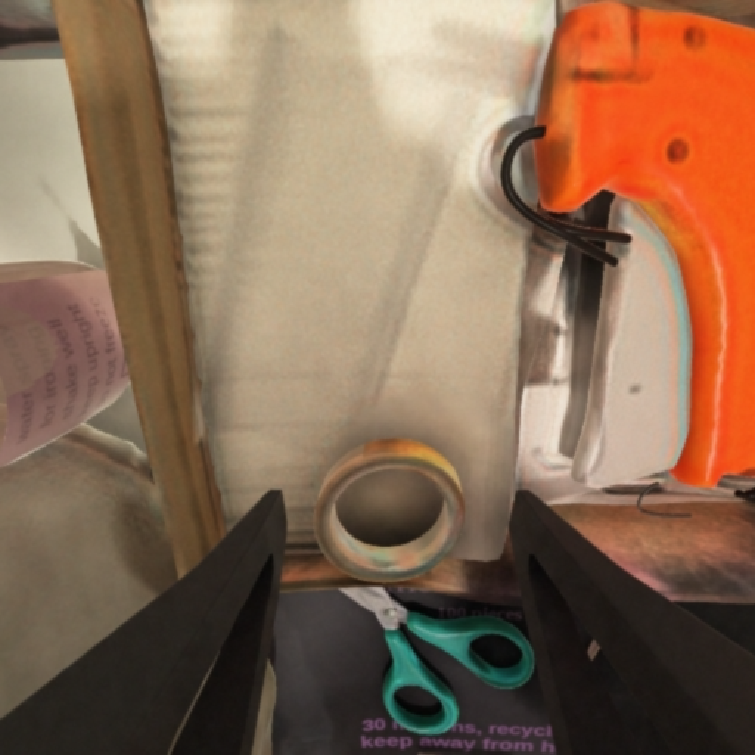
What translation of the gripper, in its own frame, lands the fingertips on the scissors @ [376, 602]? Left 0.6 cm / down 10.2 cm / forward 3.8 cm
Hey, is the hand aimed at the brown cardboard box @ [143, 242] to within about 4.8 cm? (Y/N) N
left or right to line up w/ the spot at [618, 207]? Right
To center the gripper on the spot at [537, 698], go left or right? Right
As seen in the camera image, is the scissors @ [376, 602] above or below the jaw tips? Below
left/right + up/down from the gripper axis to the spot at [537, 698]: Right 7.3 cm / down 15.9 cm
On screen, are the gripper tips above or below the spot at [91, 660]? Above
